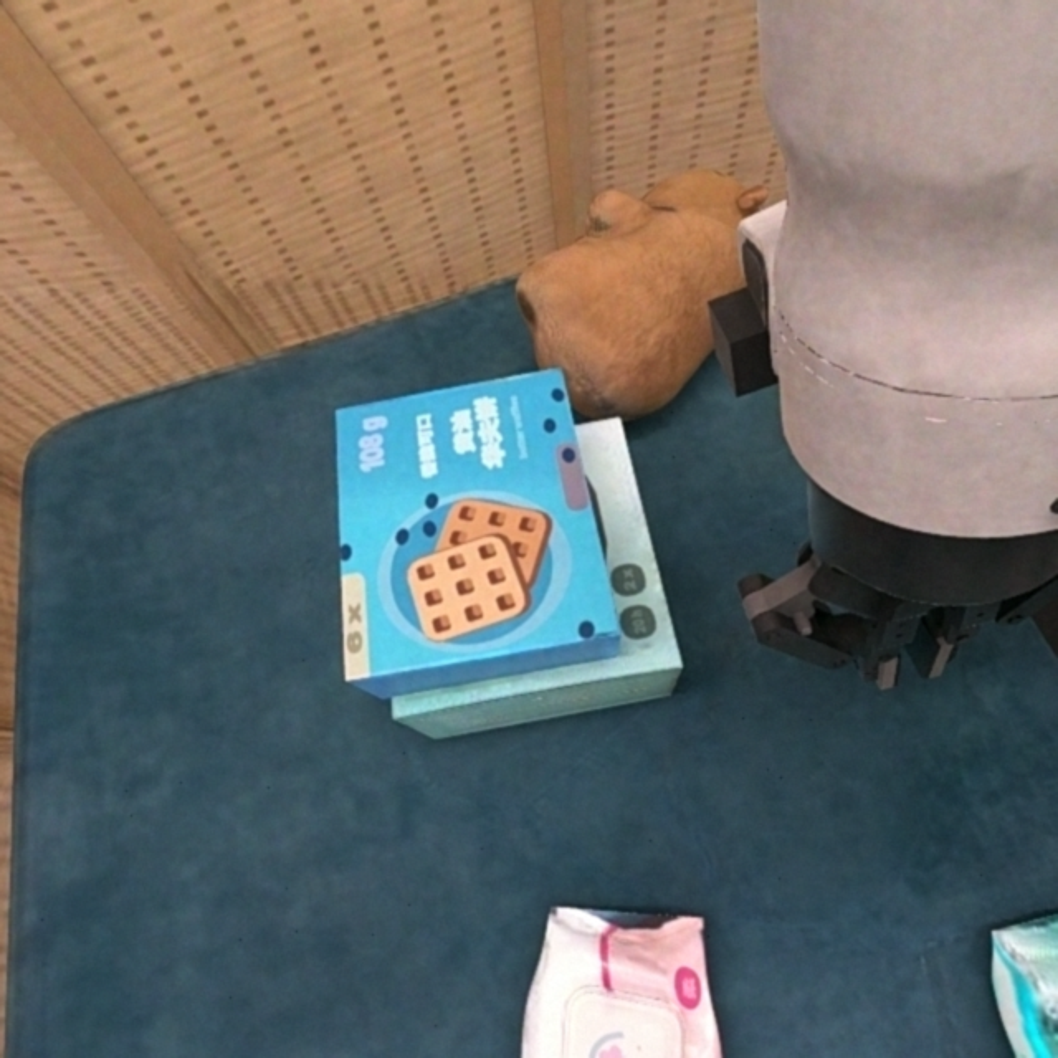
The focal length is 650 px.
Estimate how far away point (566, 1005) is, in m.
0.350
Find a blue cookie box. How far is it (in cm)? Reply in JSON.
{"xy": [506, 552], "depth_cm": 33.1}
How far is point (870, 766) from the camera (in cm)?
40.6
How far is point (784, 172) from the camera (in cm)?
96.8
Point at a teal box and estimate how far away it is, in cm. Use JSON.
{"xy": [630, 680], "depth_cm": 36.2}
